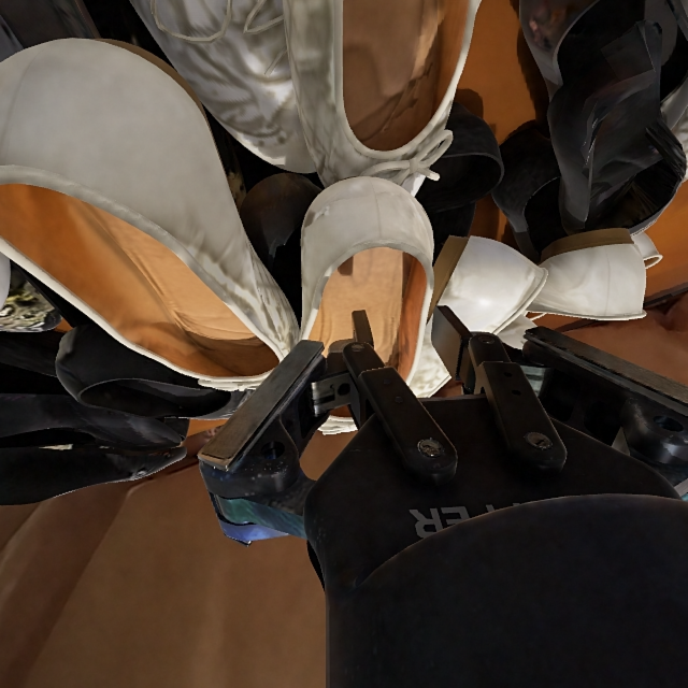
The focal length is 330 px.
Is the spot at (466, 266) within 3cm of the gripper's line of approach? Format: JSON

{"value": false}

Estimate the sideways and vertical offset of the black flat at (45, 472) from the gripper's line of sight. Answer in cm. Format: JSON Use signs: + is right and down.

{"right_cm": -28.3, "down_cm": 15.8}

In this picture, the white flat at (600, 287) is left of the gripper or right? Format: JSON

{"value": "right"}

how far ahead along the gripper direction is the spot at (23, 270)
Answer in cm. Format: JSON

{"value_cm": 6.3}

